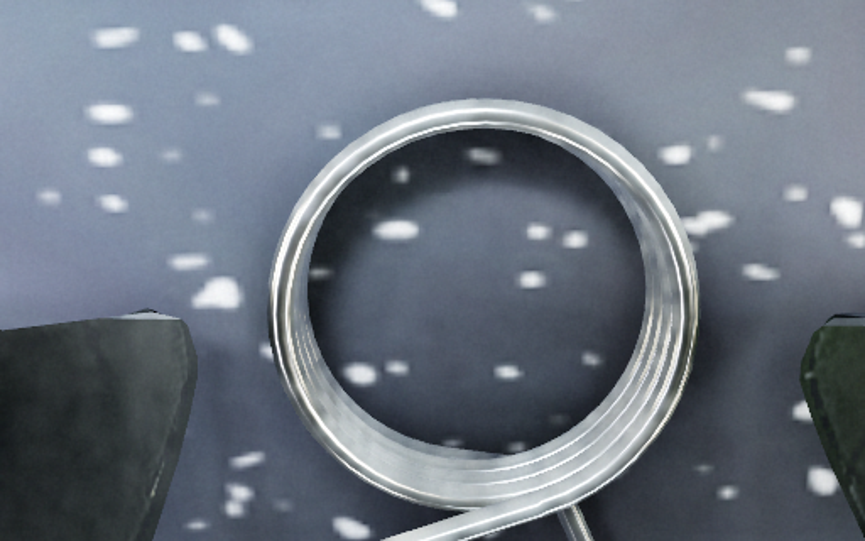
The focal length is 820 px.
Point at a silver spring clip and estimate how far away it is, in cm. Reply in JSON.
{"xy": [666, 369], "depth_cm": 11.1}
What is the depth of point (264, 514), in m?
0.135
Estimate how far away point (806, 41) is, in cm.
11.9
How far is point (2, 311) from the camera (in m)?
0.126
